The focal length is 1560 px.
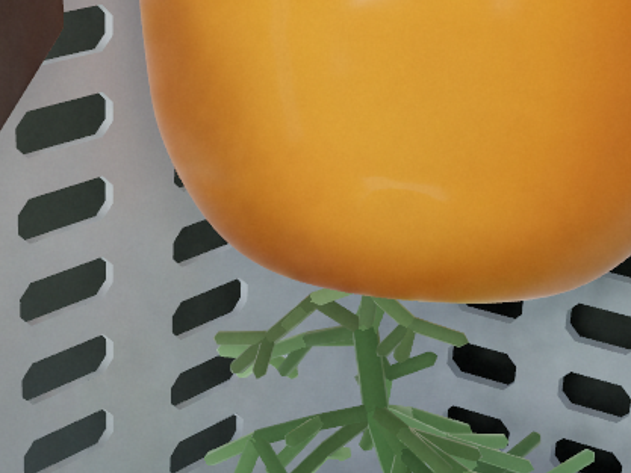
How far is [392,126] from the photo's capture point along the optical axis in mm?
101

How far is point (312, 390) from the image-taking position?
0.160 m

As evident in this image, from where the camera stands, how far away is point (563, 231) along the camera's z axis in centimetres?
10.6

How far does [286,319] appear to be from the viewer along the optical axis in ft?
0.404

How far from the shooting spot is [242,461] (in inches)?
4.76

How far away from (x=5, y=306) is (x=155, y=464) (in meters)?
0.027

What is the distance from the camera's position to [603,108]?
101 mm

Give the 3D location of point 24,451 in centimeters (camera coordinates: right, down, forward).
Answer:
(-2.4, 1.8, 13.1)

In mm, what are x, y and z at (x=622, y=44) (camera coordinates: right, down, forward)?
(20, -12, 100)

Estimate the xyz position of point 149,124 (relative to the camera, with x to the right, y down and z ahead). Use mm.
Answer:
(-14, -9, 130)

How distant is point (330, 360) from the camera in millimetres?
160

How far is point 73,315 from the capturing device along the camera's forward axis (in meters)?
0.130

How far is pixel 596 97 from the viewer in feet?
0.331
